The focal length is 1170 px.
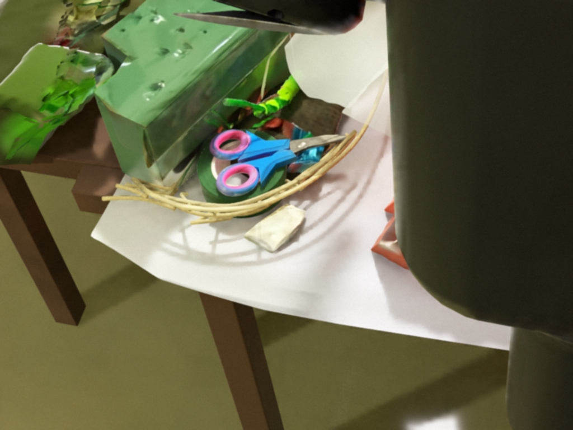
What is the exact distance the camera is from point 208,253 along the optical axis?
1041mm

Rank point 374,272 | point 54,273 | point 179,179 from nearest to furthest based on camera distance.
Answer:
point 374,272 < point 179,179 < point 54,273

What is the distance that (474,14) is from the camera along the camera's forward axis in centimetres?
34.6

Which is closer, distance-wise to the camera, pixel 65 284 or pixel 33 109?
pixel 33 109

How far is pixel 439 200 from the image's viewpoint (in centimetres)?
42.0

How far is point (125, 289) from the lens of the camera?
1.712 m

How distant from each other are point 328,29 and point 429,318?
22.68 inches

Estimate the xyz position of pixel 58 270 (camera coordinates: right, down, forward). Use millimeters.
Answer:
(-310, 75, 1588)

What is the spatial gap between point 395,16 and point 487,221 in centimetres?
8.4

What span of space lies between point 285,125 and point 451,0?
0.738 metres

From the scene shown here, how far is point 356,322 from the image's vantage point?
0.998 m

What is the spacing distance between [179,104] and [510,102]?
0.670 metres

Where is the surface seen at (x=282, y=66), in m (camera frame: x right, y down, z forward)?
(-0.004, -0.141, 1.110)

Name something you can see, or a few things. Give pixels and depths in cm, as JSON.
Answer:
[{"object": "open weave cane basket", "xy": [221, 211], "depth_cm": 101.3}, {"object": "green bag", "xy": [60, 92], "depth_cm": 105.1}, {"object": "blue handled scissors", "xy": [260, 153], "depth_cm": 105.4}, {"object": "small off-white block", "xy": [279, 220], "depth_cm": 103.9}]

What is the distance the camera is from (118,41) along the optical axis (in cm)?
105.4

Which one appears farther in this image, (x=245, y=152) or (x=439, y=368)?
(x=439, y=368)

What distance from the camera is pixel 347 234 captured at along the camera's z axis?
40.81 inches

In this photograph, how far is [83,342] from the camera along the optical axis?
1.667 m
